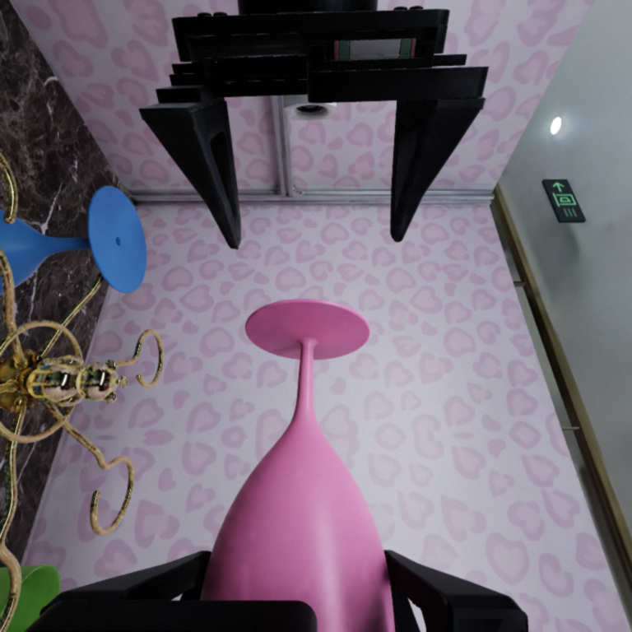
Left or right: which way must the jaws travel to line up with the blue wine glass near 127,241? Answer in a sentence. Aligning the TCP with the blue wine glass near 127,241 requires a shift to the left.
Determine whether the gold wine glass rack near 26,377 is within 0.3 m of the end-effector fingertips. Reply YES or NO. YES
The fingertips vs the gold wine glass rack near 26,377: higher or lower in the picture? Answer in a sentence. In the picture, the fingertips appear lower than the gold wine glass rack near 26,377.
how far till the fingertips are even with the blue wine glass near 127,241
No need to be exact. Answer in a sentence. The gripper's remaining advance to be level with the blue wine glass near 127,241 is 0.08 m.
